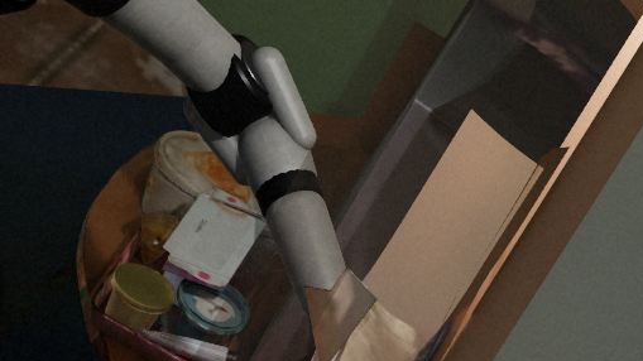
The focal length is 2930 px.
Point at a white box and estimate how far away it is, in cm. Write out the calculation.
Location: (206, 226)
Opposite edges: (180, 220), (242, 261)
Size in the image = √((242 - 180)² + (261 - 220)²) = 74 px
Physical size ≈ 8.3 cm
Distance = focal length × physical size / size in the image = 2930 × 8.3 / 74 = 328.6 cm
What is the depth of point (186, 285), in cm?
327.6
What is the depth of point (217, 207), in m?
3.359
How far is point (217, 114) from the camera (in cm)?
290.0
